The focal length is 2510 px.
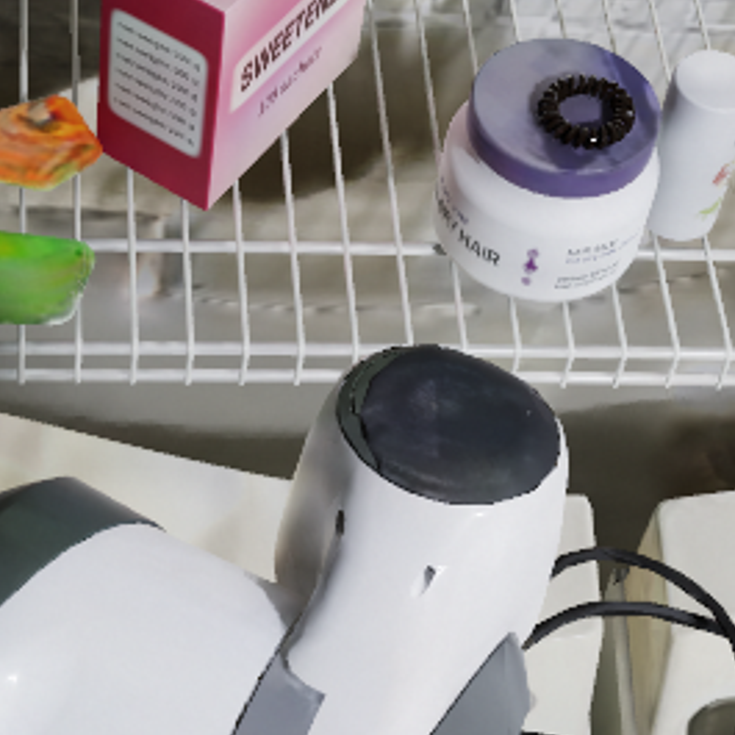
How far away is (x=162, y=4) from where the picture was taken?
3.673ft

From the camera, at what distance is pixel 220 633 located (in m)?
0.720

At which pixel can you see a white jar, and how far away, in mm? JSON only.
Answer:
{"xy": [603, 239], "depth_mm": 1158}

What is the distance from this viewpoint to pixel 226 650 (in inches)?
28.22

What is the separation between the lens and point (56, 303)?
1.139m

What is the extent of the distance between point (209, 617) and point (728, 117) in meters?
0.519

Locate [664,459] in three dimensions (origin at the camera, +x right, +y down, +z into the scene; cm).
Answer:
(21.2, 6.5, 179.5)

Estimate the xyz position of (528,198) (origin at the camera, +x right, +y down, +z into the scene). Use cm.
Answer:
(7.3, -7.7, 114.2)

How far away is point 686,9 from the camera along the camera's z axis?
144.8cm

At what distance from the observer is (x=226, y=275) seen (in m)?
1.601

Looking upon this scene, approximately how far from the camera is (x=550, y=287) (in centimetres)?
117.5

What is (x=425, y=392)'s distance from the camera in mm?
746
